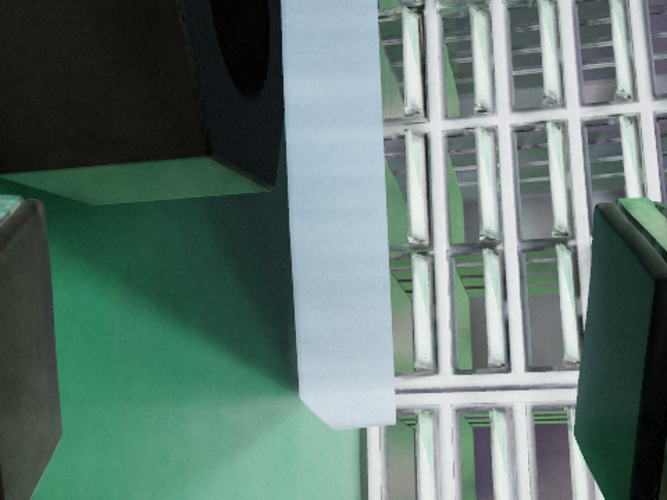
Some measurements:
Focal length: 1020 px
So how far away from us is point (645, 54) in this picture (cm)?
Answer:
62.9 cm
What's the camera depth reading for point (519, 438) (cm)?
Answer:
58.4 cm
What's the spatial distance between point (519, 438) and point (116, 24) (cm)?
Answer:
44.1 cm
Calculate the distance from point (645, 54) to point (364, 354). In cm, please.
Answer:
54.3 cm
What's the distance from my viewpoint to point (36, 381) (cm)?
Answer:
10.0 cm
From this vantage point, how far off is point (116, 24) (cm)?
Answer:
19.6 cm
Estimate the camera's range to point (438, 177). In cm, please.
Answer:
63.7 cm
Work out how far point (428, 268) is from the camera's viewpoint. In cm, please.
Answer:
62.4 cm
